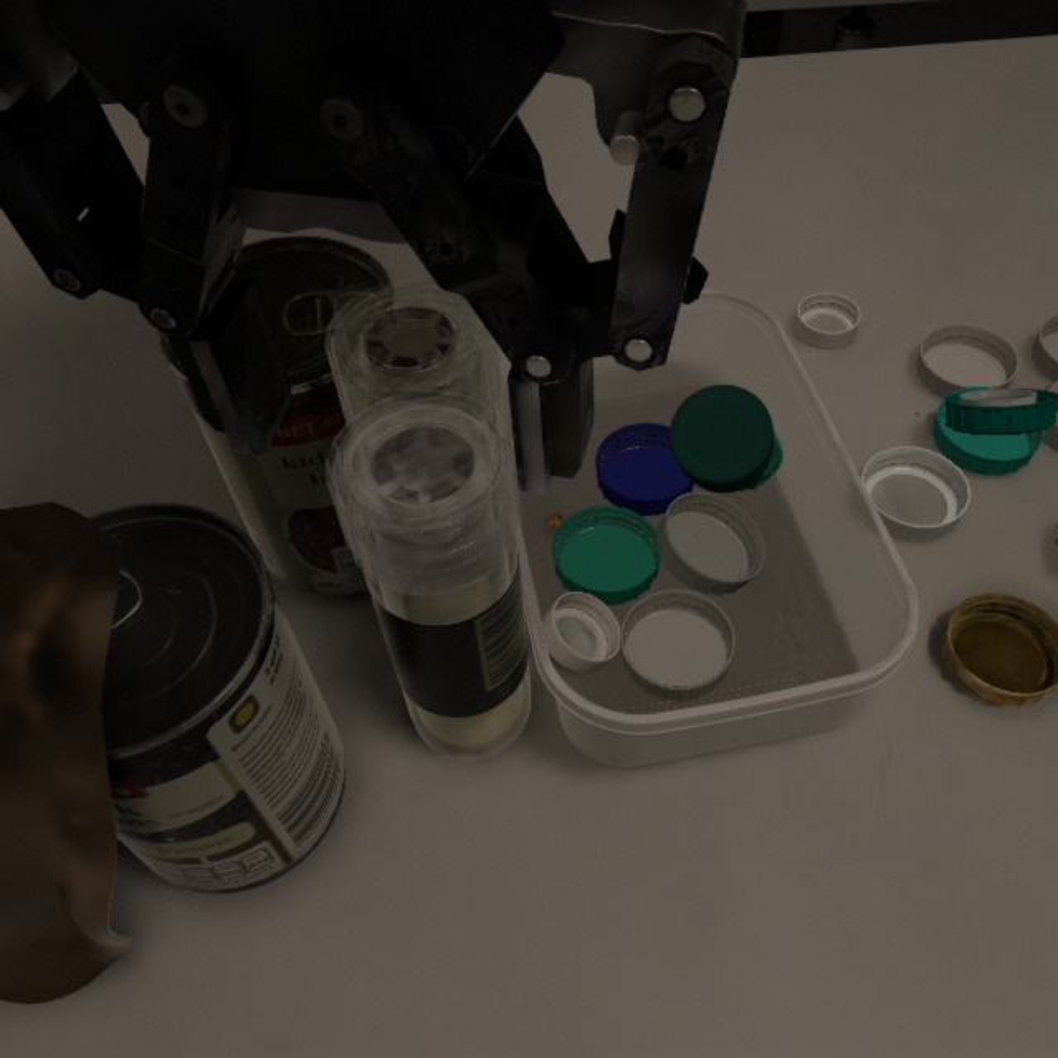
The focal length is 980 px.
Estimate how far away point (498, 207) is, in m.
0.178
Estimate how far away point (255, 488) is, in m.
0.330
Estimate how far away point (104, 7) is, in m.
0.150
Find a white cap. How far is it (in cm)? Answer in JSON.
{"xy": [903, 475], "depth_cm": 39.9}
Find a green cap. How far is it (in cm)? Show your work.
Position in the image: (738, 440)
Edge pixels: (721, 385), (721, 492)
Size in the image = 492 - 385 = 107 px
True size ~ 4.1 cm
Depth = focal length * true size / size in the image = 980 * 4.1 / 107 = 37.6 cm
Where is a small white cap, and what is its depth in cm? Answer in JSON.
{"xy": [567, 625], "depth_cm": 35.2}
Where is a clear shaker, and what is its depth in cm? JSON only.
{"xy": [410, 460], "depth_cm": 23.8}
